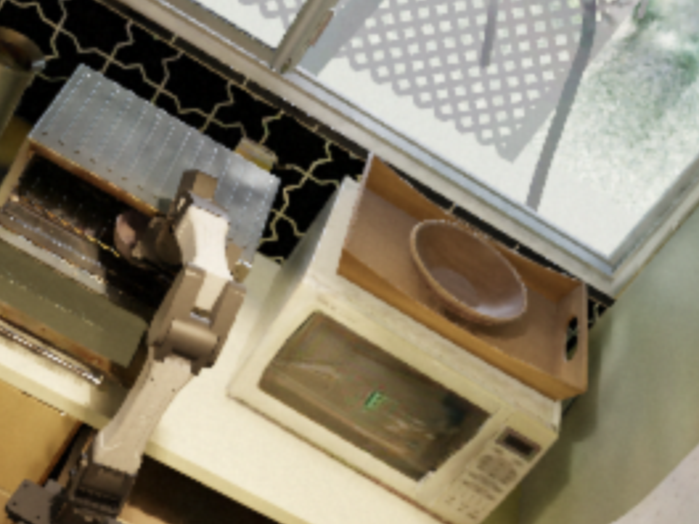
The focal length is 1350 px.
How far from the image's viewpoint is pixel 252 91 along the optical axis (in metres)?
2.595

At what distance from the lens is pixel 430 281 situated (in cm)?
232.9

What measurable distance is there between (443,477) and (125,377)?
22.93 inches

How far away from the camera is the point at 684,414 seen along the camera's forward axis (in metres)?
2.198

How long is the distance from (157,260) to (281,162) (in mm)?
563

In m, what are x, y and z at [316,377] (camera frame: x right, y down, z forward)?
(-0.056, 0.198, 2.325)

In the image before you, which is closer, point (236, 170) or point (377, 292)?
point (377, 292)

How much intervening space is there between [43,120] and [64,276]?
0.262 m

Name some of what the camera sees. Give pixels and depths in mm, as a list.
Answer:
- white microwave (305,342): 2294 mm
- brown bowl (446,271): 2474 mm

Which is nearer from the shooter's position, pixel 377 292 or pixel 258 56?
pixel 377 292

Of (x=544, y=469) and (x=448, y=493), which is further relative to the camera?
(x=544, y=469)

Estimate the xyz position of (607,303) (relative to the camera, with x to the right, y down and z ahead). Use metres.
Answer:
(0.528, 0.084, 2.742)

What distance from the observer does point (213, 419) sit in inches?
92.53

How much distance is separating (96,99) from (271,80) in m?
0.373

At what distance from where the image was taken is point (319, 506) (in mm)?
2328

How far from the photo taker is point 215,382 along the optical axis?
2.426 metres

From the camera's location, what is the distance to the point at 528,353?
244.0 centimetres

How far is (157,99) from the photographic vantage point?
2.633m
